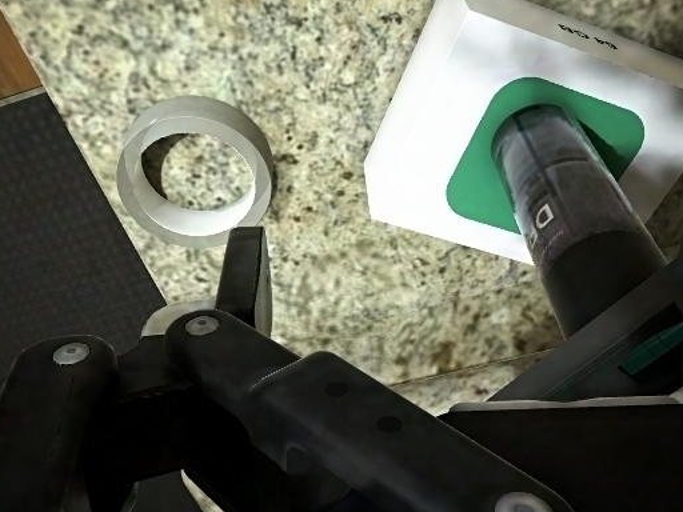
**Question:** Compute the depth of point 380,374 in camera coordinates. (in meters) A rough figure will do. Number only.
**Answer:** 0.56

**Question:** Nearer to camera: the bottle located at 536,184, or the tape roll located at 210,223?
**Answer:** bottle

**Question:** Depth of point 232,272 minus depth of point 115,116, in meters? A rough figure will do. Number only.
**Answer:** -0.36

